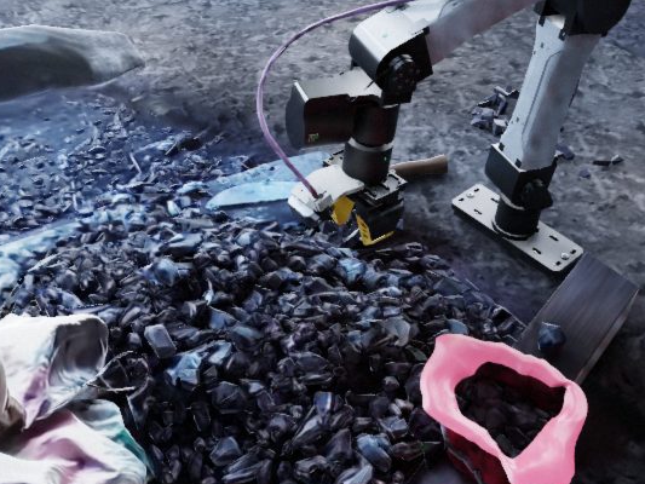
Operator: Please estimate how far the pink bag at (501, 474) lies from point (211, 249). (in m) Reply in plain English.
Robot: Estimated: 0.44 metres.
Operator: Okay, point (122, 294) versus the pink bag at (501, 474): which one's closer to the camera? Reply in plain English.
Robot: the pink bag at (501, 474)
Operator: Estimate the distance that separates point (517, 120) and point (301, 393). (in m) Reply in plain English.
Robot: Just about 0.45 metres.
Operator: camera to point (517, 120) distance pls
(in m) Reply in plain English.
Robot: The camera is 0.93 metres from point (517, 120).
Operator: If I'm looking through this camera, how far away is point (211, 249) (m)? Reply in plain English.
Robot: 0.92 metres from the camera.
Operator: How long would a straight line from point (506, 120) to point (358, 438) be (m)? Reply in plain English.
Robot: About 0.73 metres, straight-line.
